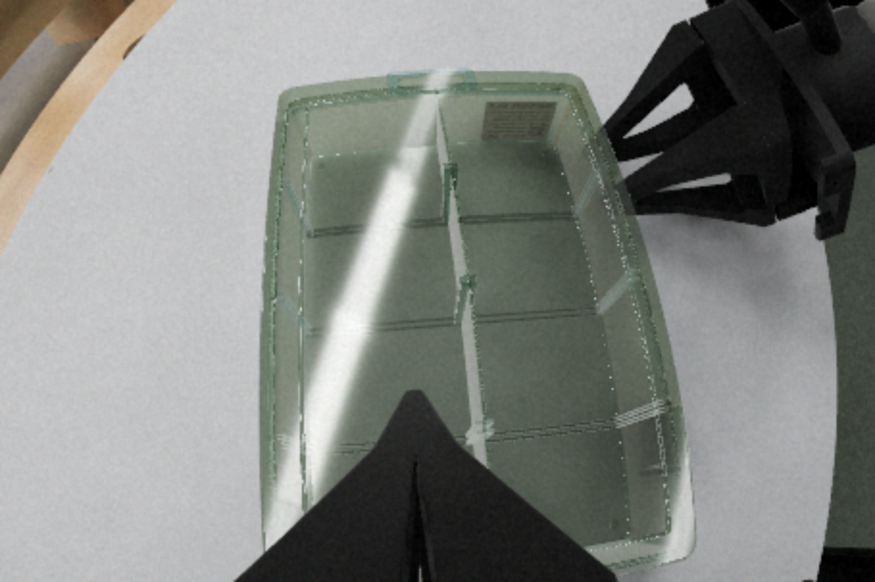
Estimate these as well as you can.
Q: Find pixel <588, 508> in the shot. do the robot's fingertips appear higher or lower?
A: higher
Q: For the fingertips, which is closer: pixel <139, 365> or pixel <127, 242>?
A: pixel <139, 365>
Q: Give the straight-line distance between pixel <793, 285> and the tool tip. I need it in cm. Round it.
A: about 23cm
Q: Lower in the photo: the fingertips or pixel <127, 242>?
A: the fingertips
